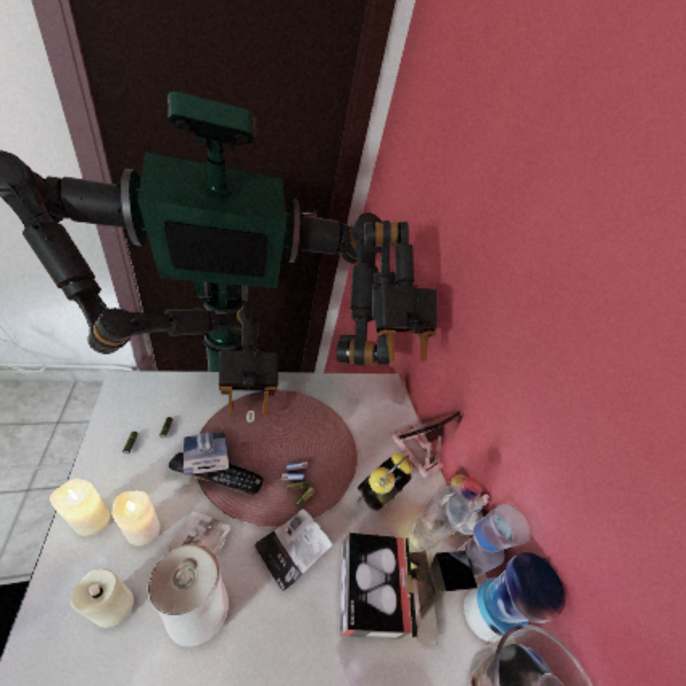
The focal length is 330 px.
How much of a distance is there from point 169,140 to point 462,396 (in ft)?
4.164

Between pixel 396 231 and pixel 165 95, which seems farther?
pixel 165 95

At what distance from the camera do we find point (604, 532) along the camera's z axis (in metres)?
0.436

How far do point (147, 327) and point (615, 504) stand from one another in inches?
36.32

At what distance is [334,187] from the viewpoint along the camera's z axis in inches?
56.38

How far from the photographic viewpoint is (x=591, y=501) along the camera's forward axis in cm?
45.9

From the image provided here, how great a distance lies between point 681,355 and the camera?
1.266 ft

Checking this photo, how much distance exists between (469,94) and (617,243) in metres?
0.577

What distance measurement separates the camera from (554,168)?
59.6 centimetres

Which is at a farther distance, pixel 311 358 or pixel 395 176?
pixel 311 358

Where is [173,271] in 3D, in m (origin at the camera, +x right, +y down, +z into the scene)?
(-0.455, -0.170, 0.952)

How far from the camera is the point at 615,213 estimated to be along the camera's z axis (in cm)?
48.6

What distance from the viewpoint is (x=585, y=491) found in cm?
47.0

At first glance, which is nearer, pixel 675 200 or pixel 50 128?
pixel 675 200

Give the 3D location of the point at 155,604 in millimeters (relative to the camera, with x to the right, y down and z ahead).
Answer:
(-214, 307, 350)

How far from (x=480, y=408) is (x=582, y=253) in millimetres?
349

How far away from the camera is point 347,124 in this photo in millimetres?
1307
